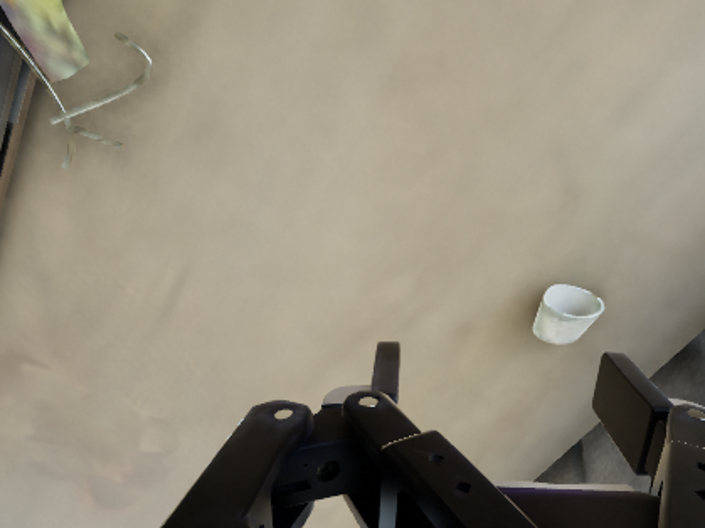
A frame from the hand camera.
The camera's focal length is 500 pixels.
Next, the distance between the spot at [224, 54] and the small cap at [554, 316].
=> Best guess: 6.4 inches.
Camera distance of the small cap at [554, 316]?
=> I'd say 7.9 inches.
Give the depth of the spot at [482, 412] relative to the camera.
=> It's roughly 10.4 inches from the lens.
